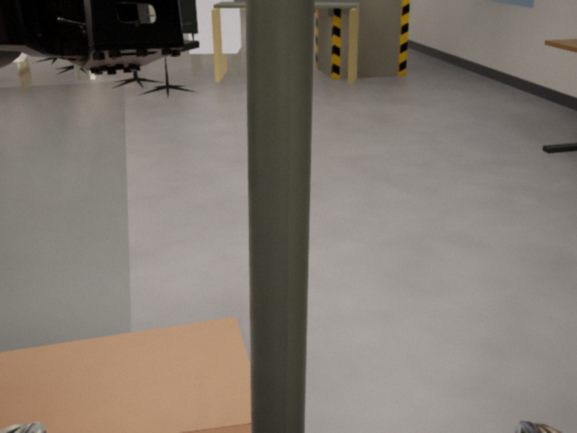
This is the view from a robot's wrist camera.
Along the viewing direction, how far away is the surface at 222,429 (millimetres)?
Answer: 1999
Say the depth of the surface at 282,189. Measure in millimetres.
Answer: 182
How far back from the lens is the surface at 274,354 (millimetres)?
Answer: 202
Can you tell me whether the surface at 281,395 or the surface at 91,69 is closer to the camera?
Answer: surface at 281,395
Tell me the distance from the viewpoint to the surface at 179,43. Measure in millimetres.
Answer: 315
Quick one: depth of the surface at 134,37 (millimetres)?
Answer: 305
